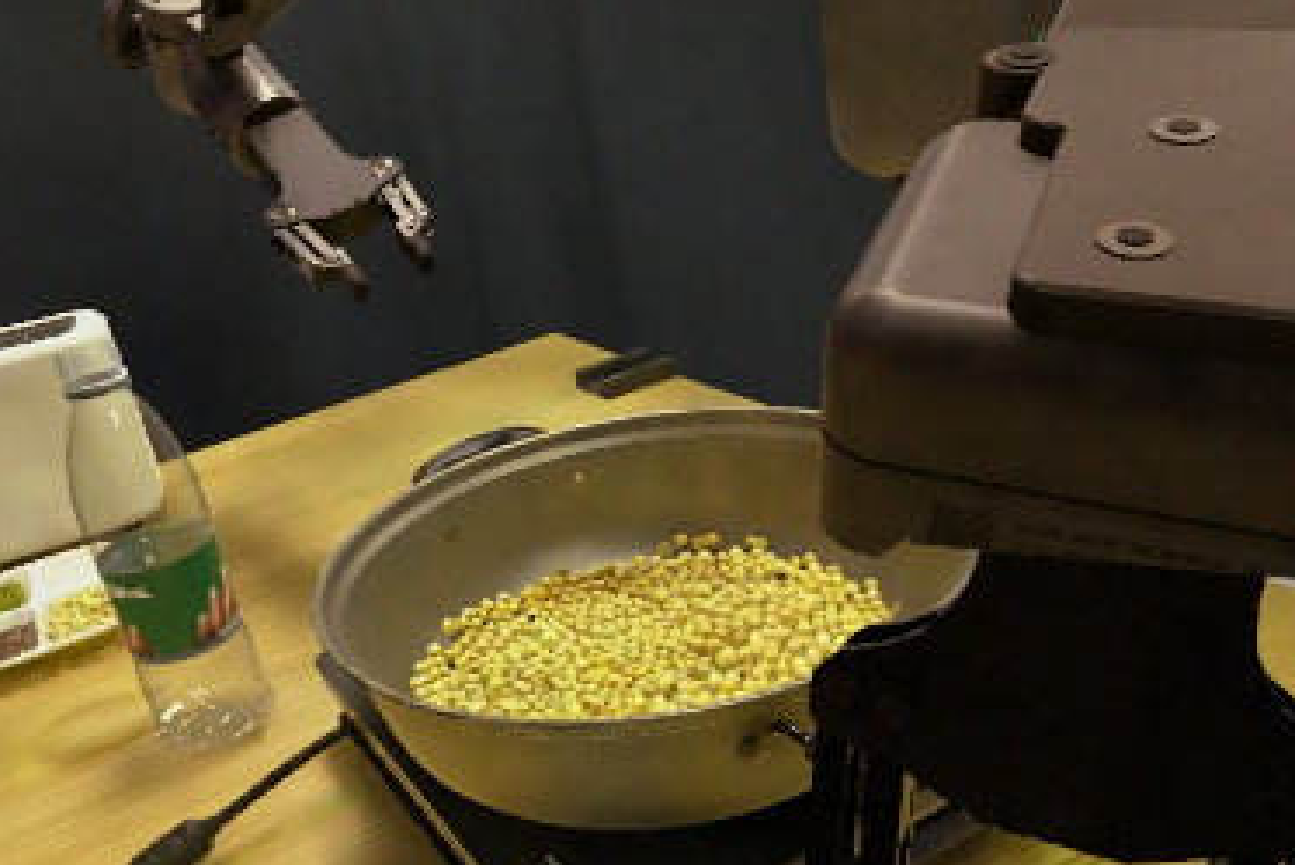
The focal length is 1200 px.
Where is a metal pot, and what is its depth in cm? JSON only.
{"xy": [400, 606], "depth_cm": 57.2}
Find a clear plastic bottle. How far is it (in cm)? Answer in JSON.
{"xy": [164, 630], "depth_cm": 62.9}
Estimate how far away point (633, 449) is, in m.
0.626
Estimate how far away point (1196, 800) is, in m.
0.195
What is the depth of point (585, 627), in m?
0.580
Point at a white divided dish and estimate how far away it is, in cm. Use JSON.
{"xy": [67, 571], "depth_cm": 92.3}
